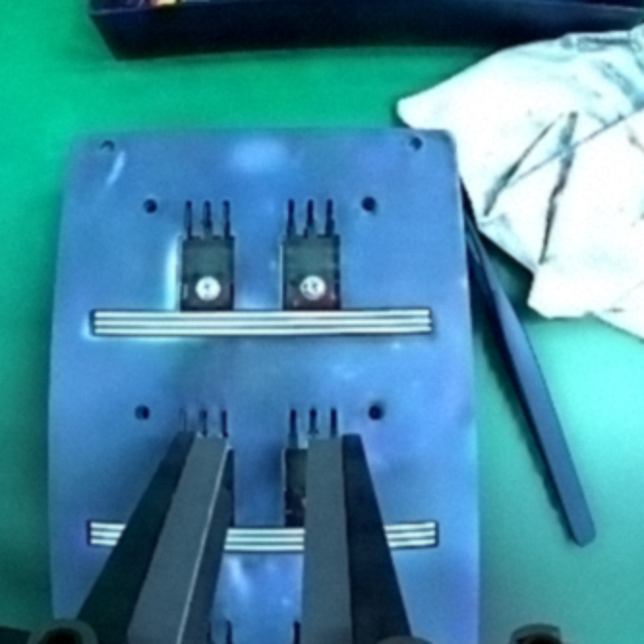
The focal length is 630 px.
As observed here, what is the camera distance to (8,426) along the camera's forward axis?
0.684 feet

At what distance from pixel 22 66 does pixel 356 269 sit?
6.88 inches

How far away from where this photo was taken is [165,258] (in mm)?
172

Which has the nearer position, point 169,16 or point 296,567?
point 296,567

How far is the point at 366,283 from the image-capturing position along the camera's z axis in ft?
0.567

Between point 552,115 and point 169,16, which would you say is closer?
point 169,16

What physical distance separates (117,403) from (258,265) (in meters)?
0.054

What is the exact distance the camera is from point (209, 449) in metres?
0.135

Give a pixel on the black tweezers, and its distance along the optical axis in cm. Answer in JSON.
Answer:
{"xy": [501, 323], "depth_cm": 21.0}

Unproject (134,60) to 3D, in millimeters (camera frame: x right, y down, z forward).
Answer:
(-77, -105, 233)

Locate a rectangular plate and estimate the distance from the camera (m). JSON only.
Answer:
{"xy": [223, 173], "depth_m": 0.176}

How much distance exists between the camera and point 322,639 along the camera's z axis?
0.085 m

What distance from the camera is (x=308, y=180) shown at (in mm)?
177

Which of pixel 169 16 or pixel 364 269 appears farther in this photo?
pixel 169 16

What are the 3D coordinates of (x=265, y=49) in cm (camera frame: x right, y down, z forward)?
(-2.2, -10.7, 23.3)

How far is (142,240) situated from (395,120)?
113 mm

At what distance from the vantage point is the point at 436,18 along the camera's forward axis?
216 mm

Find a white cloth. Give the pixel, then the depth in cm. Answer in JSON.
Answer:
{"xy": [557, 138], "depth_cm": 22.2}

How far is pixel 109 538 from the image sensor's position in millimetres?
162

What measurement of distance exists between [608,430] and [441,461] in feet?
0.293
